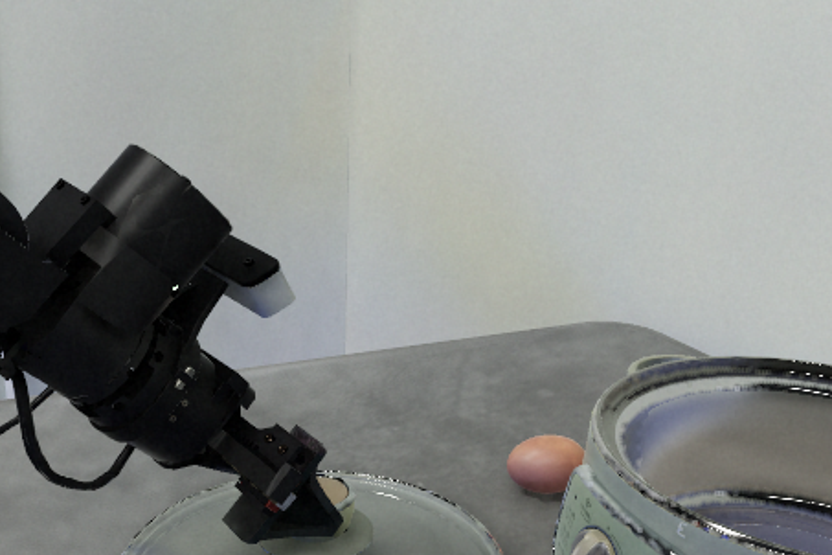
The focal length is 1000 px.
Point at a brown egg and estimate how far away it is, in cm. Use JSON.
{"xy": [550, 456], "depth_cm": 70.9}
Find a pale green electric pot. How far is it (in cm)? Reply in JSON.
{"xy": [702, 521], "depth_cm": 44.0}
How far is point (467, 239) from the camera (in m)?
1.365
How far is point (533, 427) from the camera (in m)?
0.832
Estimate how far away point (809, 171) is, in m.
0.872
